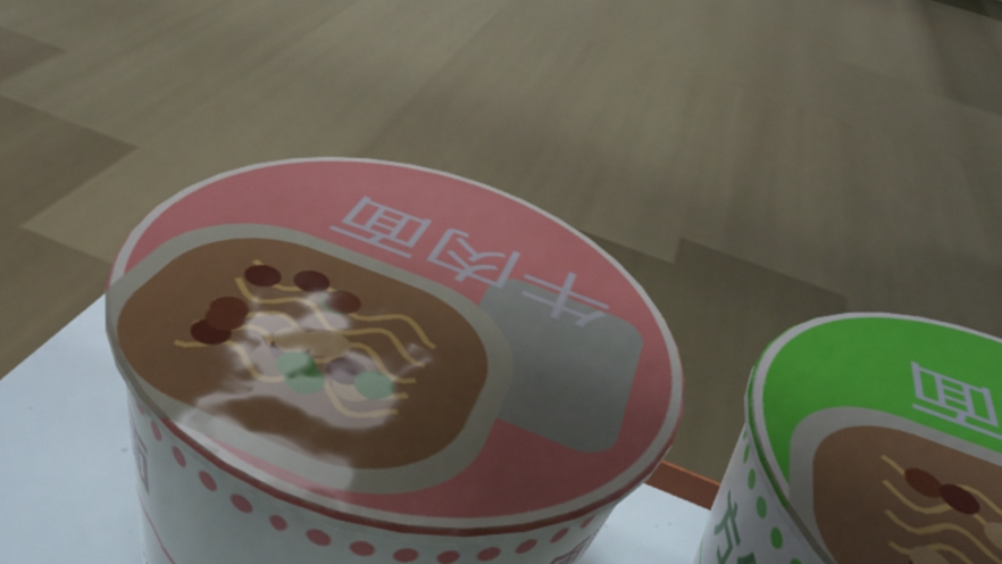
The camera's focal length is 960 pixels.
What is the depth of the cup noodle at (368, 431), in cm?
19.3
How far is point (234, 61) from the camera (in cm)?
81.7
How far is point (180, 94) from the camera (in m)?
0.749
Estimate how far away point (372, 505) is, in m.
0.166
